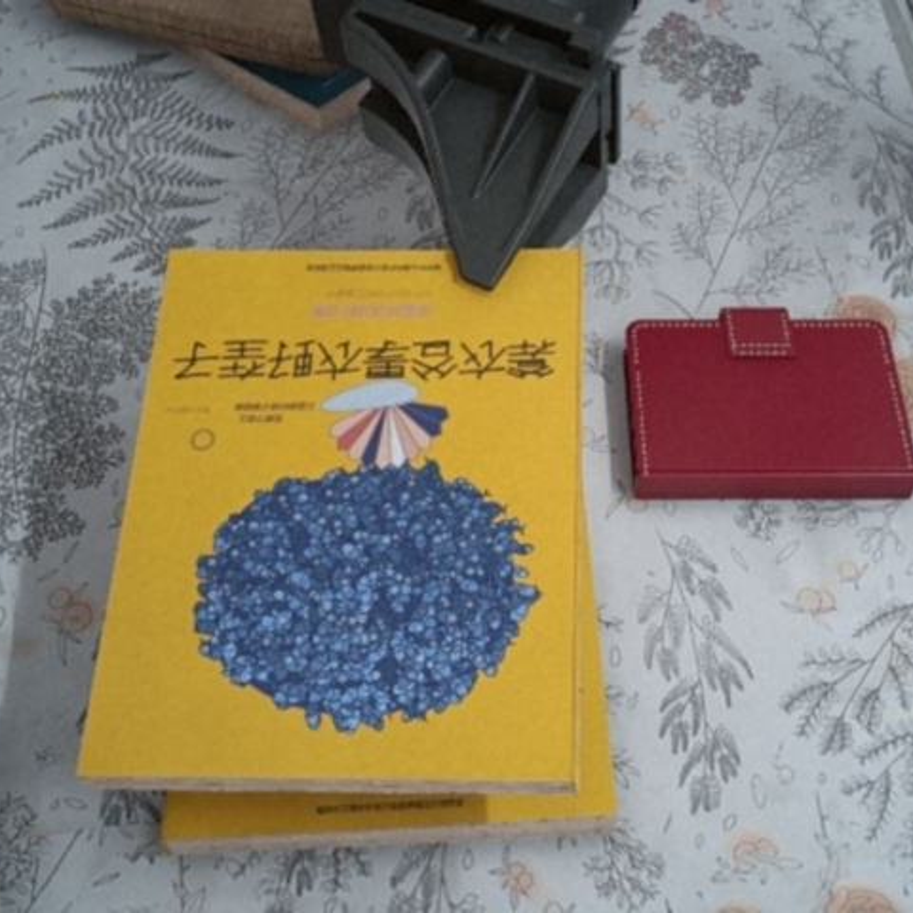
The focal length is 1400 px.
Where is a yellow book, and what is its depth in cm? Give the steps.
Position in the image: (398, 455)
Endpoints: (124, 515), (581, 522)
Size in pixels = √((581 − 124)² + (522 − 515)²) = 457 px
Actual size ≈ 14.3 cm
Depth = focal length × actual size ÷ size in pixels = 1400 × 14.3 ÷ 457 = 43.8 cm
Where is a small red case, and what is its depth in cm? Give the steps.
Position in the image: (704, 379)
Endpoints: (626, 403), (904, 403)
Size in pixels = 904 − 626 = 278 px
Actual size ≈ 10.8 cm
Depth = focal length × actual size ÷ size in pixels = 1400 × 10.8 ÷ 278 = 54.4 cm
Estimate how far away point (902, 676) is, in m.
0.487
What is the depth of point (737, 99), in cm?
67.2
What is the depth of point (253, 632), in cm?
41.6
